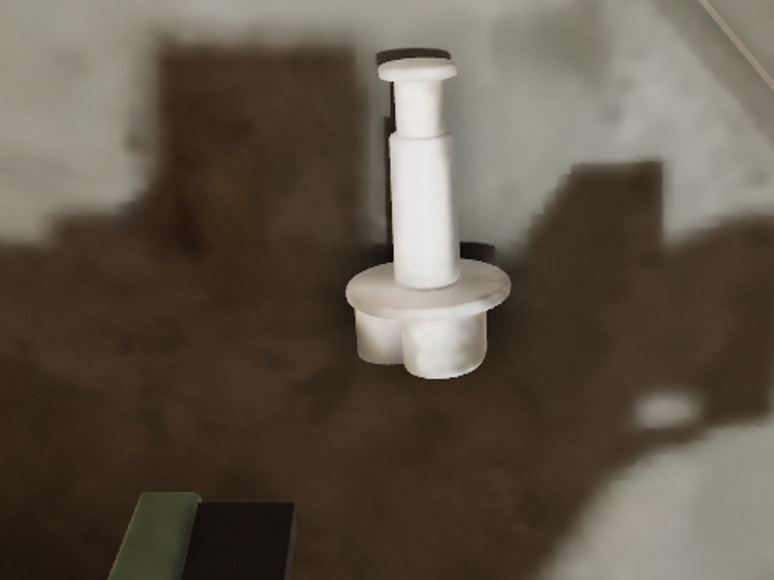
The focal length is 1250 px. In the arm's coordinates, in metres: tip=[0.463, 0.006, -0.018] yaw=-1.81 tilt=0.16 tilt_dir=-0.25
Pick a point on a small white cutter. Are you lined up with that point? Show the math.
Small white cutter: pixel (416, 313)
Going straight down, the gripper lands at: (511, 188)
Gap right in the image ≈ -0.014 m
Gap up in the image ≈ -0.007 m
Image right, in the arm's axes = (cos(yaw), sin(yaw)) = (cos(-1.81), sin(-1.81)) = (-0.237, -0.972)
Image up, in the arm's axes = (-sin(yaw), cos(yaw)) = (0.972, -0.237)
Move = gap right * image right + gap up * image up = -0.014 * (-0.237, -0.972) + (-0.007) * (0.972, -0.237) = (-0.003, 0.015) m
New position = tip + move = (0.463, 0.006) + (-0.003, 0.015) = (0.460, 0.021) m
Length of the move = sqrt((-0.003)^2 + 0.015^2) = 0.015 m
Lined up (within 0.02 m)? 0.015 < 0.02, so yes
